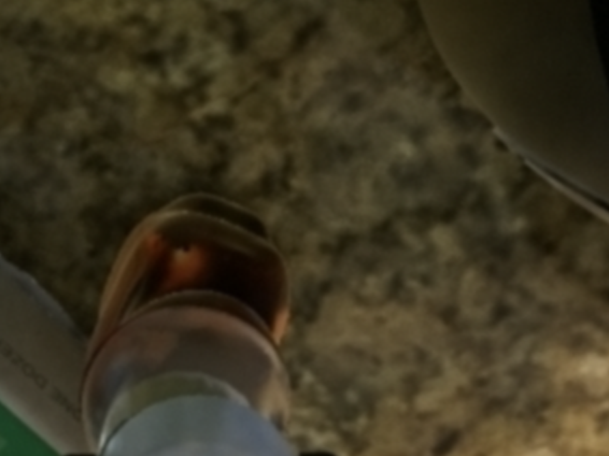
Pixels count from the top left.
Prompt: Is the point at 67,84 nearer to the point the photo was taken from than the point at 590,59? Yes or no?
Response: No.

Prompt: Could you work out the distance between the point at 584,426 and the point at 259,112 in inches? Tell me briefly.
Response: About 6.2 inches.

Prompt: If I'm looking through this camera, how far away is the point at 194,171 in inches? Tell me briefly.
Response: 14.0 inches, roughly.

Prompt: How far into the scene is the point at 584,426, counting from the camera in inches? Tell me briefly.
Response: That's 15.3 inches.

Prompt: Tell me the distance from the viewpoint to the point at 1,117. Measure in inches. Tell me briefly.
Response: Maybe 13.6 inches.

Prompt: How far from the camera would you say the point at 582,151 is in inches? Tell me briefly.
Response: It's 7.6 inches away.

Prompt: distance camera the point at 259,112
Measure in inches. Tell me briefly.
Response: That's 13.9 inches.

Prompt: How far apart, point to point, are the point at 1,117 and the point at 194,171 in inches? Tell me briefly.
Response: That's roughly 2.5 inches.

